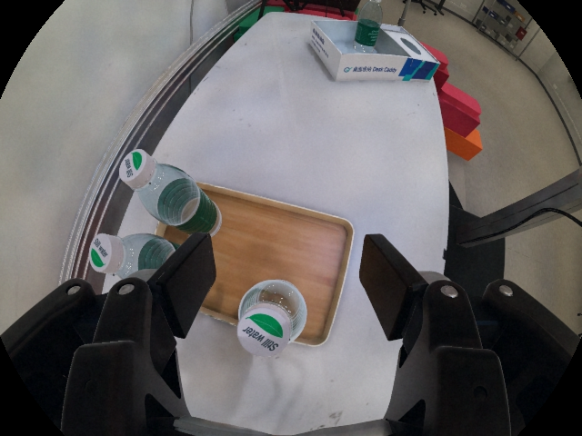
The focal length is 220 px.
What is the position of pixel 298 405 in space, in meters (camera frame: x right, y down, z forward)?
(0.012, 0.294, 0.249)

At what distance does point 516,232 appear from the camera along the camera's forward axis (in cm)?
45.0

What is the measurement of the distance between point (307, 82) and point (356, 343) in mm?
518

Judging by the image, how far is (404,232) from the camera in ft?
1.071

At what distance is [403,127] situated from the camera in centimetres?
38.7

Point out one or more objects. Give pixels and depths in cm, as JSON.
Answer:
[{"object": "water bottle", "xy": [184, 213], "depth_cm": 20.9}]

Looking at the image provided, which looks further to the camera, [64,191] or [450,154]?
[450,154]

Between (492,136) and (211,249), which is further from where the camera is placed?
(492,136)

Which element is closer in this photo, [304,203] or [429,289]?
[429,289]

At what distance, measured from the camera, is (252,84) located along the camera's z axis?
417 mm

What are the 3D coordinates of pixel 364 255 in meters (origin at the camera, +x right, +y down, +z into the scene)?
(0.030, 0.015, 0.083)

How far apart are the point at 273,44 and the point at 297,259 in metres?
0.578

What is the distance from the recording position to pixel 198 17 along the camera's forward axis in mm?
481

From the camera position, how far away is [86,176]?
14.42 inches

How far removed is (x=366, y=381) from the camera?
26.0 cm

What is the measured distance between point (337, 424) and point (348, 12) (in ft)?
4.535

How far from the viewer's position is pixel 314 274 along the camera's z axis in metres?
0.304
